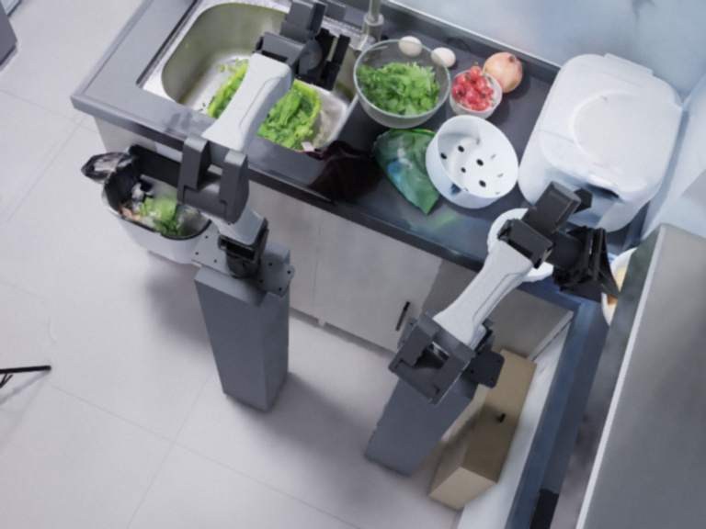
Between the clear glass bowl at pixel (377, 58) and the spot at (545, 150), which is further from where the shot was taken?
the clear glass bowl at pixel (377, 58)
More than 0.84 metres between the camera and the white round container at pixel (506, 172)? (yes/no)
yes
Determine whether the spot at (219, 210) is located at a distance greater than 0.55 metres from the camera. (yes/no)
yes
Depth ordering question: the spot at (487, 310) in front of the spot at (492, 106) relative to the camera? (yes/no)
yes
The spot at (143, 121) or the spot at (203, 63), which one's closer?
I'd say the spot at (143, 121).
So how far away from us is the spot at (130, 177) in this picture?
1.77 metres.
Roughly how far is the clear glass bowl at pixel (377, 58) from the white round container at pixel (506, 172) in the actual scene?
I get 0.38 metres.
